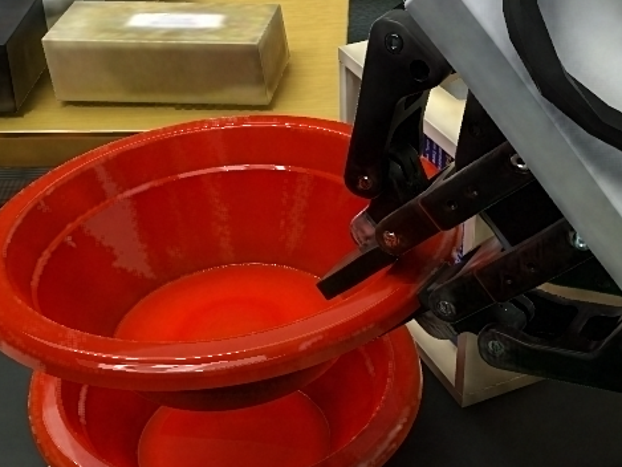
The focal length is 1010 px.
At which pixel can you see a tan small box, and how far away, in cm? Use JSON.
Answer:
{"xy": [222, 49], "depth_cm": 70.4}

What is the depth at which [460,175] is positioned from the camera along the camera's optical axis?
27.2cm

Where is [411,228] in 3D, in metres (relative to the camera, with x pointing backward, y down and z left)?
(-0.295, -0.001, -0.030)

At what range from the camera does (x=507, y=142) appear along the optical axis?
260 mm

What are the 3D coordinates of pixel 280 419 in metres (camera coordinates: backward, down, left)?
(-0.492, 0.091, 0.015)

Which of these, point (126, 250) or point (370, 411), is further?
point (370, 411)

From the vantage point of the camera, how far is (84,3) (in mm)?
783

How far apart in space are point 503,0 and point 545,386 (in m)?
0.391

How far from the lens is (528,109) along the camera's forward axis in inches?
6.03

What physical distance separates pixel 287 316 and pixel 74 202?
3.78 inches

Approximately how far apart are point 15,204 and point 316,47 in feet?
1.525

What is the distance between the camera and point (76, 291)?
15.12 inches

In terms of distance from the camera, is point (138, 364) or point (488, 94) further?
point (138, 364)

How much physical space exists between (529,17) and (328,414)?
37.2 cm

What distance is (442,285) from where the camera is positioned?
11.88 inches

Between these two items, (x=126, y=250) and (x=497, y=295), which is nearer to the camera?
(x=497, y=295)

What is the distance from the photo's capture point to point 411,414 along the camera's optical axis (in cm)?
42.5

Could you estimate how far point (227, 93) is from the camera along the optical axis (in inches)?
28.20
